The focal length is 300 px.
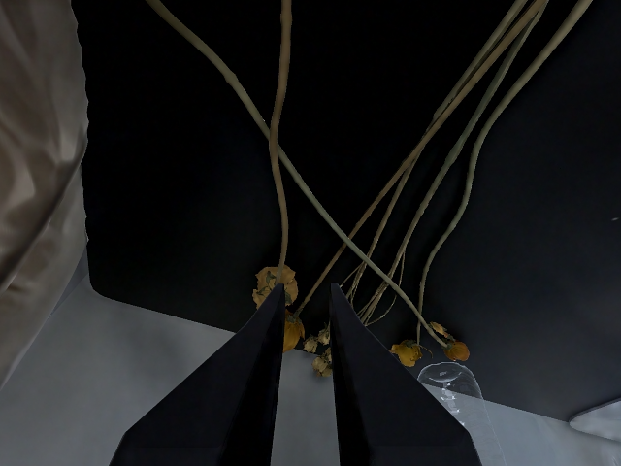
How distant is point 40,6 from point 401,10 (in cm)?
14.0

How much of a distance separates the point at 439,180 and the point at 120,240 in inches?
9.71

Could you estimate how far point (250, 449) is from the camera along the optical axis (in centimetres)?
7.2

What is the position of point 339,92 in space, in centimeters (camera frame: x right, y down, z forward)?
(1.6, -7.7, 16.2)

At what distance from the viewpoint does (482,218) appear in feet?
0.679

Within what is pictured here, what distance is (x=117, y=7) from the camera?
0.146m

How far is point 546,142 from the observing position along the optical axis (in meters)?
0.170

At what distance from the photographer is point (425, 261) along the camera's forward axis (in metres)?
0.237

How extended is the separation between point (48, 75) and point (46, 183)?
37 mm

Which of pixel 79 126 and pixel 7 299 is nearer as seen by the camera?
pixel 7 299

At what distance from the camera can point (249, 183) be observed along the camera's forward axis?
7.98 inches

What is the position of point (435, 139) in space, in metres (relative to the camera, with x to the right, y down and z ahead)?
(0.074, -0.055, 0.174)

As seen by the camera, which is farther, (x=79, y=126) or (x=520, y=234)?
(x=520, y=234)

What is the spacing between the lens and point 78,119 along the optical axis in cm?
14.0

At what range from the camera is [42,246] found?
0.142 metres

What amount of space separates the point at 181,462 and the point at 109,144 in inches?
7.95

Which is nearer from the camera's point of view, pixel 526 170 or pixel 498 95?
pixel 498 95
